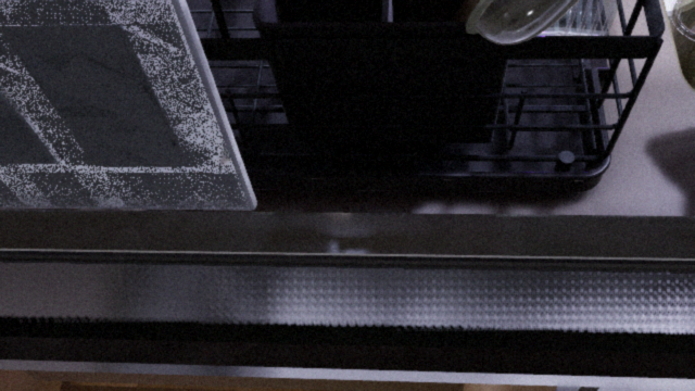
Prompt: What is the true 3D distance from the spot at pixel [114, 353] to the spot at pixel [629, 158]?
Response: 32.0 cm

Prompt: Say the depth of the spot at pixel [629, 158].
Response: 42.2 cm

Prompt: camera to the spot at pixel [646, 154] distance pls
Response: 42.3 cm

Prompt: How far is the spot at pixel [300, 130] from where the picture was taken?
Response: 40.2 cm

